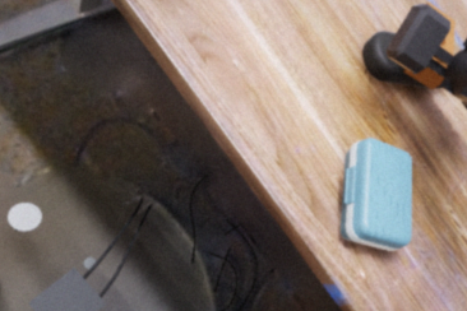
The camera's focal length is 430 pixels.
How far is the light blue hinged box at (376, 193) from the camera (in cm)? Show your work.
True size ≈ 12.1 cm
Edges: (376, 138), (376, 247)
Size in pixels = 247 - 138 = 109 px
Depth = focal length · true size / size in pixels = 430 · 12.1 / 109 = 47.7 cm
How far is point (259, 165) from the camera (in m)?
0.450
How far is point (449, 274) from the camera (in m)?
0.554
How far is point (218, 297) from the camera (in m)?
1.284
